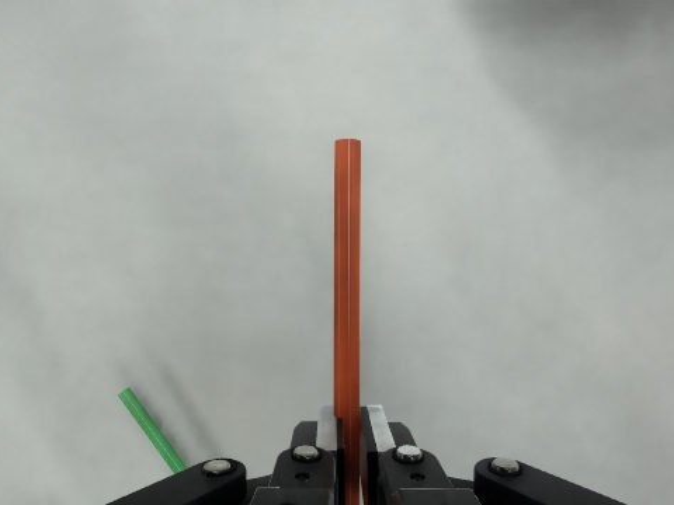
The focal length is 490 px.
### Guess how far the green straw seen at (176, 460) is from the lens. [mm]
About 274 millimeters.

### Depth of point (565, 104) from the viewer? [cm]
19.9 centimeters.

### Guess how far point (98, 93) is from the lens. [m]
The camera is 0.283 meters from point (98, 93).

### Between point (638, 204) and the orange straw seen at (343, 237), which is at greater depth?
Point (638, 204) sits farther back.

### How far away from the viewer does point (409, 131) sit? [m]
It's about 0.223 meters away.

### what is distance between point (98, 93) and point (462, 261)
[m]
About 0.228 meters apart.

